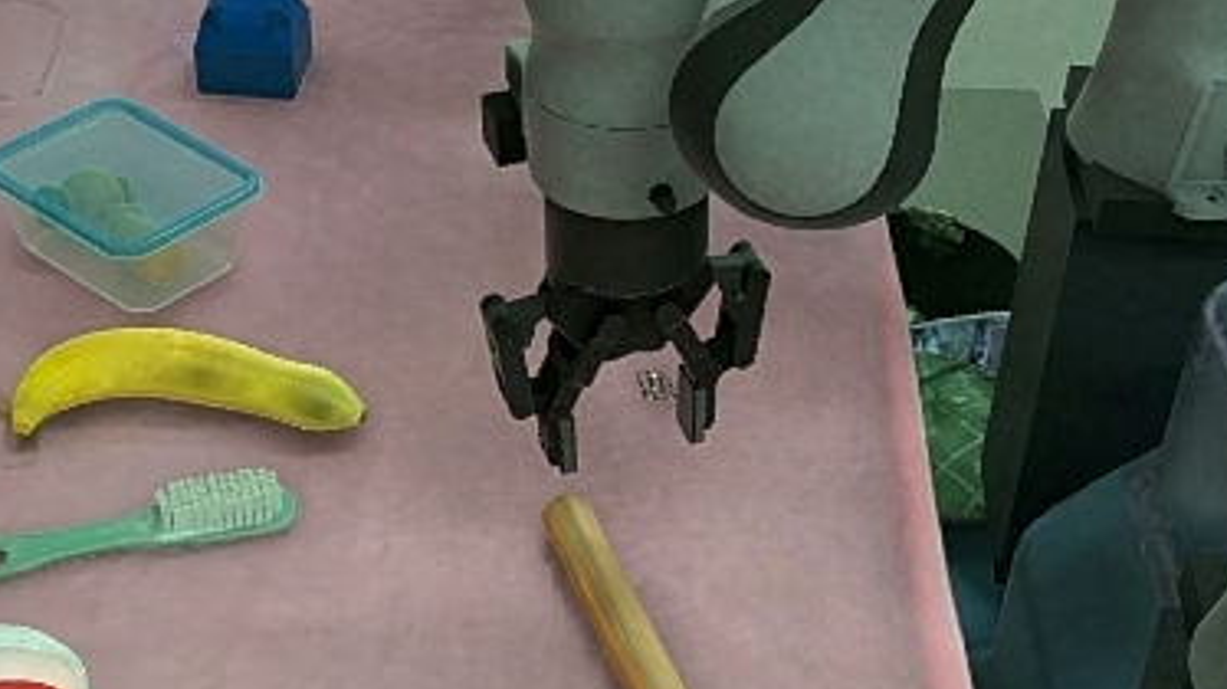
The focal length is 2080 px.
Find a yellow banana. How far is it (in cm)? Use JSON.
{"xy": [198, 355], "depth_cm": 113.5}
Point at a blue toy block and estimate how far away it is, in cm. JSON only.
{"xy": [264, 34], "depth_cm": 138.5}
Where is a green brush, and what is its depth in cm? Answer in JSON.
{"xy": [149, 529], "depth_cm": 107.2}
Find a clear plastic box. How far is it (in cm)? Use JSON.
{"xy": [185, 264], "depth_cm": 121.4}
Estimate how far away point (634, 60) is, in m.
0.84
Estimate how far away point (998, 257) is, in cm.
208.1
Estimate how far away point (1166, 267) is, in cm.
137.8
